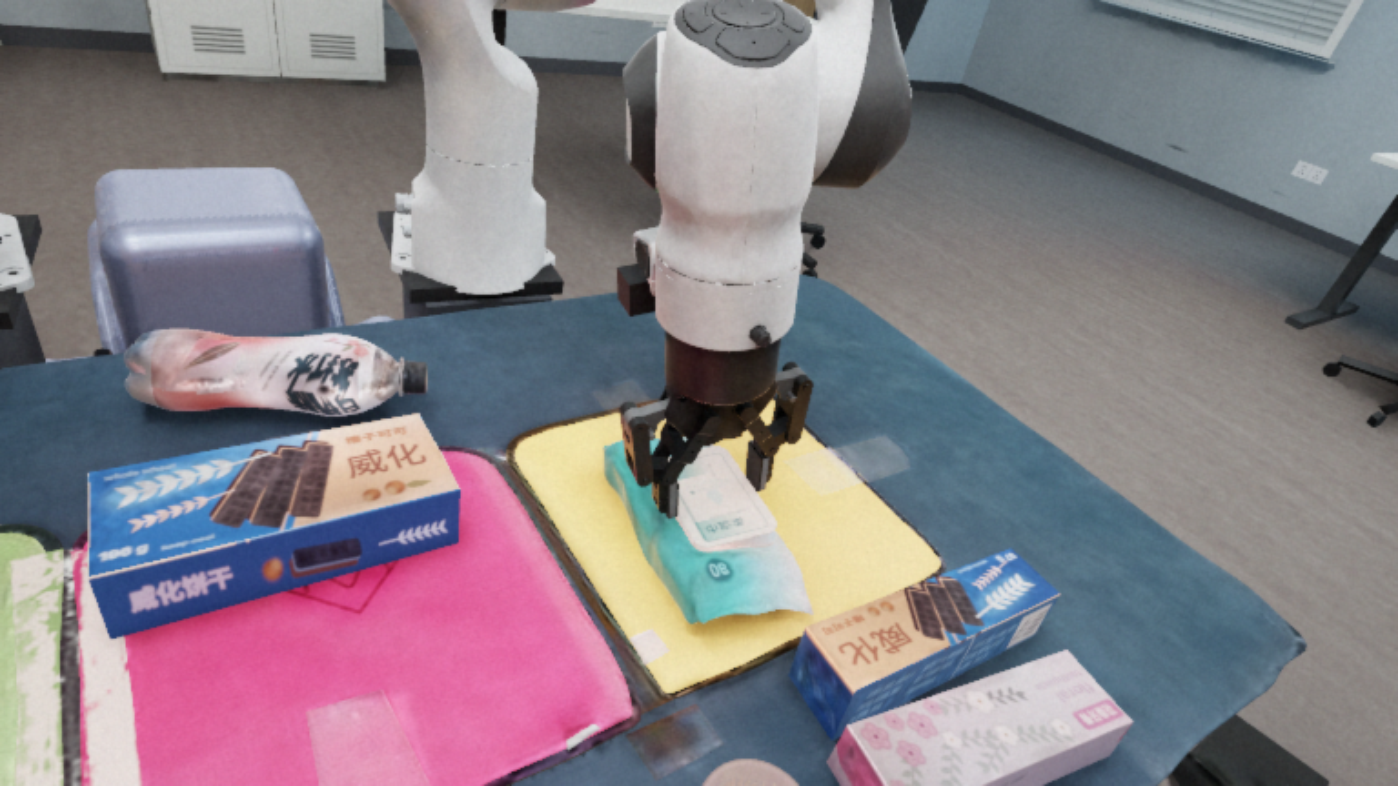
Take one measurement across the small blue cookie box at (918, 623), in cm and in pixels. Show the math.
Actual span ≈ 7.1 cm
Edges: (901, 589), (948, 680)
Span in pixels = sqrt((948 - 901)^2 + (680 - 589)^2) = 102 px
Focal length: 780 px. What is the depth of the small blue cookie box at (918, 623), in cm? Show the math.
Distance = focal length * actual span / span in pixels = 780 * 7.1 / 102 = 54.3 cm
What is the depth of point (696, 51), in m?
0.373
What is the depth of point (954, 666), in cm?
54.4
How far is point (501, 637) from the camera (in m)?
0.512
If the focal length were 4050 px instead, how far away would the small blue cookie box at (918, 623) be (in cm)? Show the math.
Distance = focal length * actual span / span in pixels = 4050 * 7.1 / 102 = 281.9 cm
